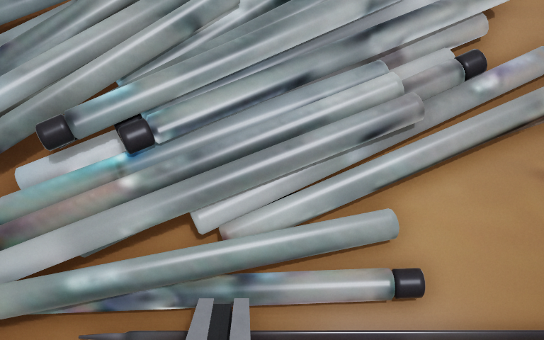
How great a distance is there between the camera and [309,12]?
176 millimetres

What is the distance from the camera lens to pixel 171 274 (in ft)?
0.497

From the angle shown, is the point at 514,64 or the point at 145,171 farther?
the point at 514,64

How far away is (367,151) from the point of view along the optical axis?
6.85 inches

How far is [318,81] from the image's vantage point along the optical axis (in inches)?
6.91

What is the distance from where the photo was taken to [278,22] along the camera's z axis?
6.88 inches

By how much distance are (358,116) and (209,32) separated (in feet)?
0.196

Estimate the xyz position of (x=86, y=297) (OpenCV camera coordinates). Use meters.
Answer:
(-0.051, 0.035, 0.149)

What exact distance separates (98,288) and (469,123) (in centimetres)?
12.2

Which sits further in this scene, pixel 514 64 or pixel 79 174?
pixel 514 64

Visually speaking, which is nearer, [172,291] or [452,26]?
[172,291]

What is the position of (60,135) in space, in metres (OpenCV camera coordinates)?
(-0.062, -0.010, 0.159)

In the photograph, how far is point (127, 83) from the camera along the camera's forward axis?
17.4 cm

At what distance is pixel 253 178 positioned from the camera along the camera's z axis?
160 mm

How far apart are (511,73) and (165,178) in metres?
0.120

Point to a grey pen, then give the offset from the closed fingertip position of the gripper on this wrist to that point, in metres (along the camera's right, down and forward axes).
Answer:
(44, 245), offset (-0.051, -0.020, 0.003)

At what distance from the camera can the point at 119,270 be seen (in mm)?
150
